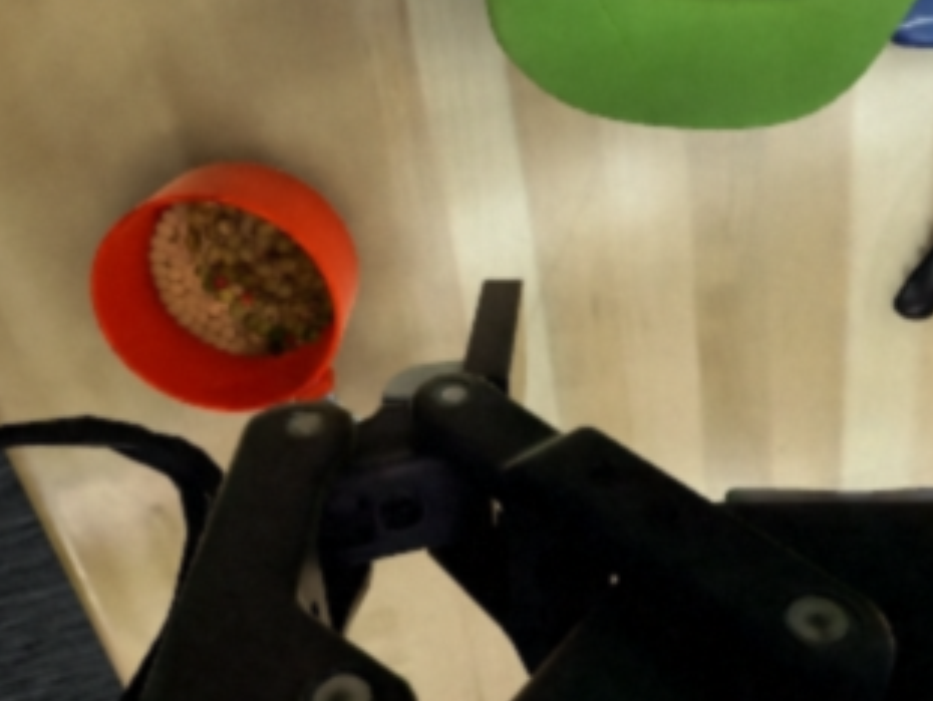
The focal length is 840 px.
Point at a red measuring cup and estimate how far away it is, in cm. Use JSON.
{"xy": [179, 350], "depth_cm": 27.9}
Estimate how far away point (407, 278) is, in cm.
28.8
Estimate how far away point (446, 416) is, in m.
0.108
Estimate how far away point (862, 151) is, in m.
0.271
